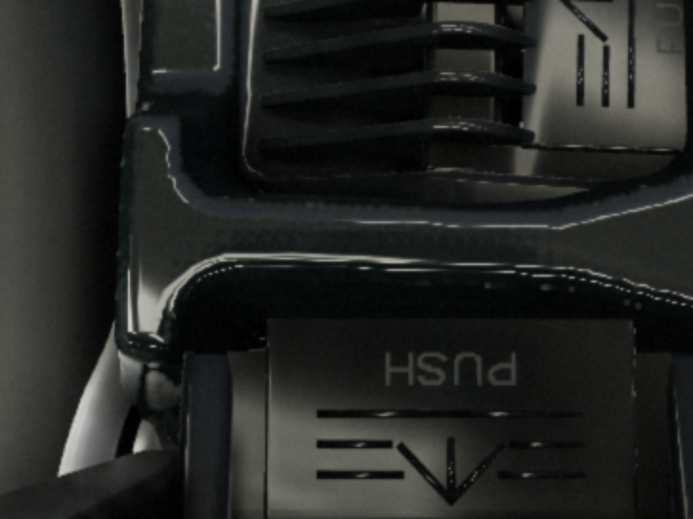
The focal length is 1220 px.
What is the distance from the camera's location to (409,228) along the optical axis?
119 millimetres

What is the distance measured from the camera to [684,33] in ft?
0.418

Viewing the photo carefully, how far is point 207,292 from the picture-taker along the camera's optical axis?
12.0 cm

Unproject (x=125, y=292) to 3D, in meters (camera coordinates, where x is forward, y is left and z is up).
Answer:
(0.119, 0.021, -0.003)

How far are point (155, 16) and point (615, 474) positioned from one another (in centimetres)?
7.2

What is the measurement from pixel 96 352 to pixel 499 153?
1.85 inches

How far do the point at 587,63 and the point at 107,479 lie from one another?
0.216ft

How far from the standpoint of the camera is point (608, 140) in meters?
0.126

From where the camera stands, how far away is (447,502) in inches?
4.09

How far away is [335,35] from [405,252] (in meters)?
0.032

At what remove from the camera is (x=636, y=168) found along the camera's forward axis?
12.7 cm

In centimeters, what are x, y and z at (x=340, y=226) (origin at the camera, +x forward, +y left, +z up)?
(11.9, 0.1, 0.3)

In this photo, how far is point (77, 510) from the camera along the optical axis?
8.3cm

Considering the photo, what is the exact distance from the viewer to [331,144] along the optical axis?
130 millimetres

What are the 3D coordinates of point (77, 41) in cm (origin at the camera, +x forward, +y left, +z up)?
(13.5, 2.9, 2.4)

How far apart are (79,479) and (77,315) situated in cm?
3.7

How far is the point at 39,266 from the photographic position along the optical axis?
129mm

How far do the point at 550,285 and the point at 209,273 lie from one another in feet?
0.109
